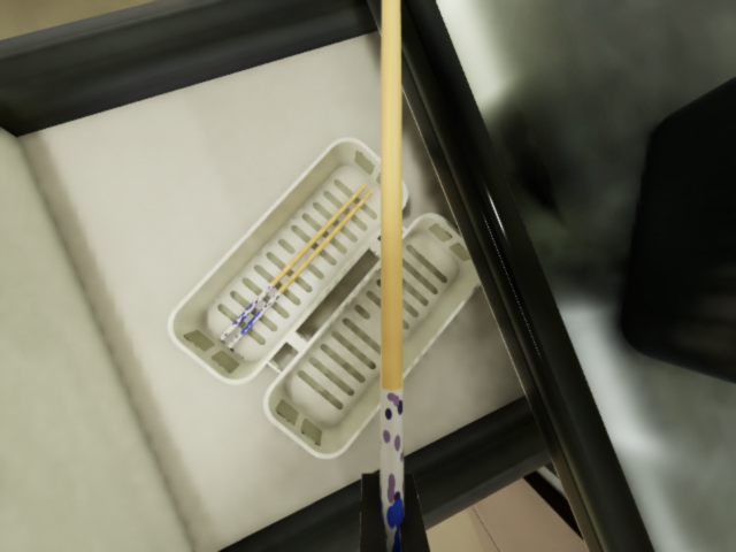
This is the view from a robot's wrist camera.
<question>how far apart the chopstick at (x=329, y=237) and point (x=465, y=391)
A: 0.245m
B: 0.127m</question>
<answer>A</answer>
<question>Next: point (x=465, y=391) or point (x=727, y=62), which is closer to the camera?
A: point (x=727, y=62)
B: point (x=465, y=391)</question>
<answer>A</answer>
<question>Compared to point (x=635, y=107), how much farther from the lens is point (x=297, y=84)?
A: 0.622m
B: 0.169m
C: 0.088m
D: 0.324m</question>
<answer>B</answer>
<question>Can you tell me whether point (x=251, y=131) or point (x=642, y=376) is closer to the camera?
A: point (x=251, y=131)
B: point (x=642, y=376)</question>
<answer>B</answer>
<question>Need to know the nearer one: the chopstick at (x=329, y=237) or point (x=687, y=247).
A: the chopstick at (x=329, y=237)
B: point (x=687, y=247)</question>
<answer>B</answer>
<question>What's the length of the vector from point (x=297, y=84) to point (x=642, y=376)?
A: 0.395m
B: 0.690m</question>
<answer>A</answer>
